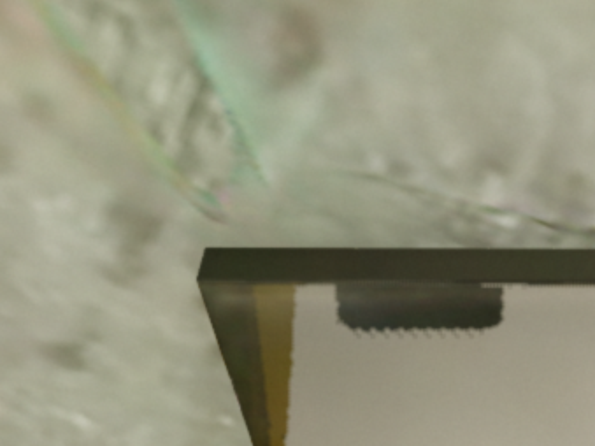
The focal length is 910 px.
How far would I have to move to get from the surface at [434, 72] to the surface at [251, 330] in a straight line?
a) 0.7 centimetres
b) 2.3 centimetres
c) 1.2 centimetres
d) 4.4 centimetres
d)
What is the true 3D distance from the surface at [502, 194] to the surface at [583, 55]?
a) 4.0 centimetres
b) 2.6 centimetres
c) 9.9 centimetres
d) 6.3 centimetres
b)
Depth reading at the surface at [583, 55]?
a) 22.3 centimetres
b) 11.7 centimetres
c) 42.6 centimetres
b)
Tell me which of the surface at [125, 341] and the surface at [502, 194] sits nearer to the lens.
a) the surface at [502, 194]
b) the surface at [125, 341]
a)
